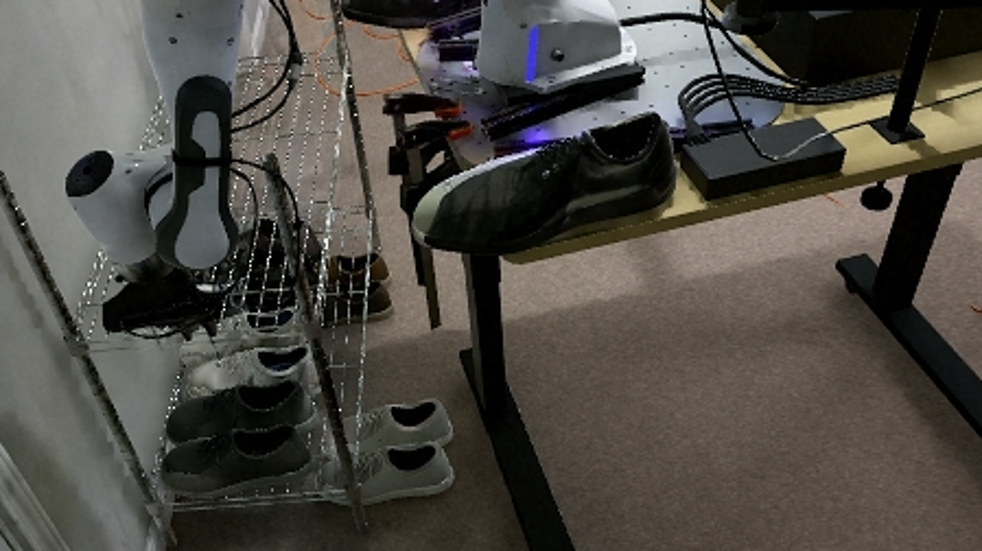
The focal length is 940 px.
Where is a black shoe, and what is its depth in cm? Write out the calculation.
Position in the image: (495, 195)
Edge pixels: (413, 236), (673, 151)
Apparent size = sqrt((673 - 413)^2 + (236 - 151)^2) = 274 px
True size ≈ 31.9 cm
Depth = focal length * true size / apparent size = 940 * 31.9 / 274 = 109.4 cm
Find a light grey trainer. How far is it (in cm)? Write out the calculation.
Position in the image: (410, 462)
Edge pixels: (400, 446), (408, 496)
Apparent size = sqrt((408 - 400)^2 + (496 - 446)^2) = 51 px
True size ≈ 10.3 cm
Depth = focal length * true size / apparent size = 940 * 10.3 / 51 = 189.8 cm
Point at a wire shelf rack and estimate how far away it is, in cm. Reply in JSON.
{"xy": [130, 455], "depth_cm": 169.0}
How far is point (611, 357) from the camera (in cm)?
217.5
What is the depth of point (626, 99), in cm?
130.0
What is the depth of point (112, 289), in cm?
177.3
